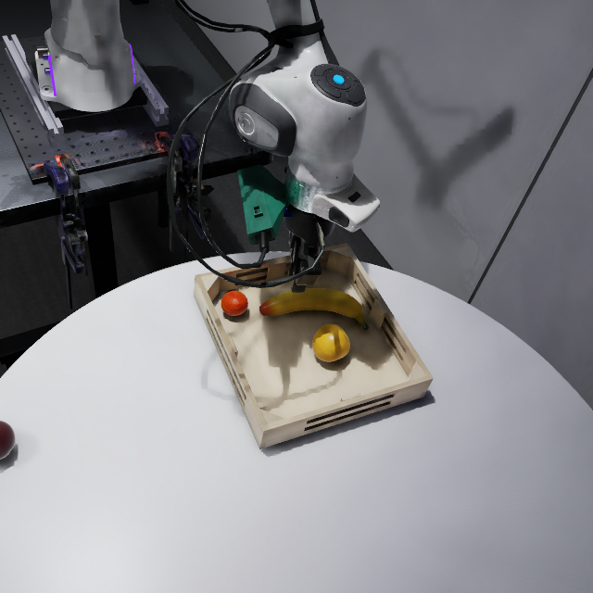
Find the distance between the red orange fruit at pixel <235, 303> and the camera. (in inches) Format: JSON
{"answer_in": 42.1}
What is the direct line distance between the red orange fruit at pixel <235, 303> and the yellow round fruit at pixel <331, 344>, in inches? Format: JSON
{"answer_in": 6.5}
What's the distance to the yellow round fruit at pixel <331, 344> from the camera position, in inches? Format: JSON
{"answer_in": 40.7}
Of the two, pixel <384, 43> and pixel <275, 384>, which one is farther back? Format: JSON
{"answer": "pixel <384, 43>"}
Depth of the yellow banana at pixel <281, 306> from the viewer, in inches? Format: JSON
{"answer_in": 43.3}
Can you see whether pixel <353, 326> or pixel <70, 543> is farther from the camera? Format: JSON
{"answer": "pixel <353, 326>"}
